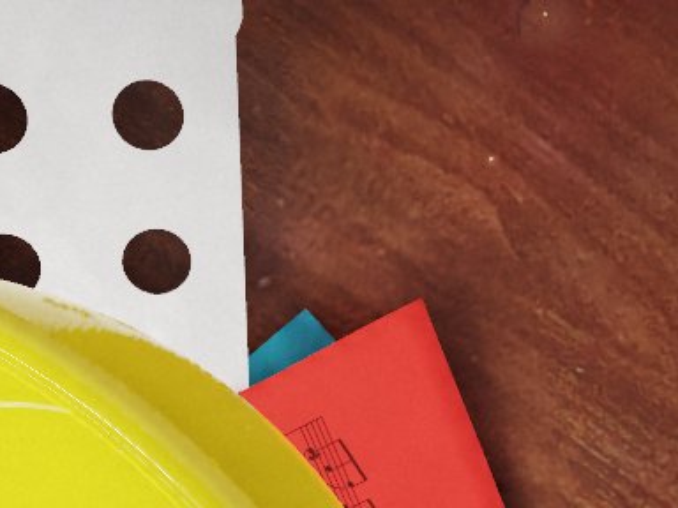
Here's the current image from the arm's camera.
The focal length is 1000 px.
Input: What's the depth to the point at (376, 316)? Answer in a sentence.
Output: The point at (376, 316) lies at roughly 34.9 centimeters from the camera.
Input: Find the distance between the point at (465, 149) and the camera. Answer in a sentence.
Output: In camera coordinates, the point at (465, 149) has a depth of 35.3 centimeters.
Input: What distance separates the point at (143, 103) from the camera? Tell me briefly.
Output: The depth of the point at (143, 103) is 34.8 centimeters.
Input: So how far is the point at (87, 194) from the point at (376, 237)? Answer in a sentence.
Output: As the crow flies, the point at (87, 194) to the point at (376, 237) is 10.5 centimeters.
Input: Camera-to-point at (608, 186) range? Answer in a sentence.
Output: In this image, the depth of the point at (608, 186) is roughly 35.6 centimeters.
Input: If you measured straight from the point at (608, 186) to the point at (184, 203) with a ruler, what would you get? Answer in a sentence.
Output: The segment joining the point at (608, 186) and the point at (184, 203) has a length of 15.6 centimeters.
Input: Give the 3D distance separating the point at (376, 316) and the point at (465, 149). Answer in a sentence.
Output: The point at (376, 316) and the point at (465, 149) sit about 6.7 centimeters from each other.
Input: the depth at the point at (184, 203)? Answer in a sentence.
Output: The estimated depth of the point at (184, 203) from the camera is 29.3 centimeters.
